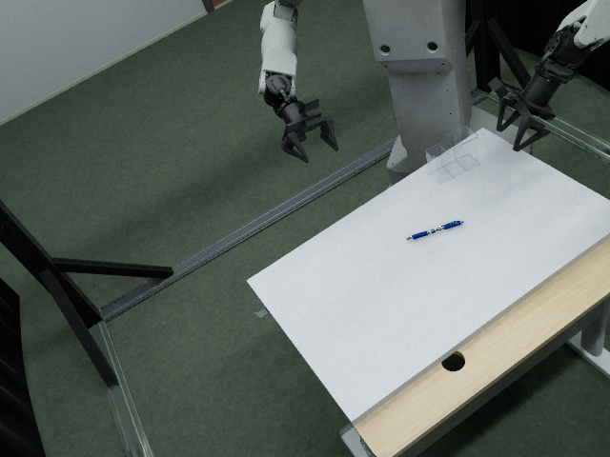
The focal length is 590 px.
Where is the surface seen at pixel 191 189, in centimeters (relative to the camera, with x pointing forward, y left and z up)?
(296.8, 57.2, 19.4)

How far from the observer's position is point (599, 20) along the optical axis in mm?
1177

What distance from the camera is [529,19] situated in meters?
2.756

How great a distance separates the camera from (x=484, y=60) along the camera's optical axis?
8.832 feet

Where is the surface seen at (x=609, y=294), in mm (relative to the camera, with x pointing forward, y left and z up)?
(1263, -651, -142)

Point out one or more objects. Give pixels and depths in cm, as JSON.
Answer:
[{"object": "clear pen holder", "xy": [466, 157], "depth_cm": 155.2}]

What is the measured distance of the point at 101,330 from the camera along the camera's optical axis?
2443 mm

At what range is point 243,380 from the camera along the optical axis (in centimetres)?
211.3

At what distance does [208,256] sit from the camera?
2572 mm

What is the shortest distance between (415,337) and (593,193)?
1.877 ft

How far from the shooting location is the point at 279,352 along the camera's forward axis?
7.056 feet

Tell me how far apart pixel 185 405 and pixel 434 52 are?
4.776ft

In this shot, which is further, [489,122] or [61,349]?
[61,349]

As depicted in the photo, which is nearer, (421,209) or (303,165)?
(421,209)

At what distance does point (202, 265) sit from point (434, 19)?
1.544 meters

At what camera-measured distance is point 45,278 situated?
222.1 cm

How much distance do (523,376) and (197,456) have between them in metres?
1.085

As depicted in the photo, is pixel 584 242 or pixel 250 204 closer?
pixel 584 242
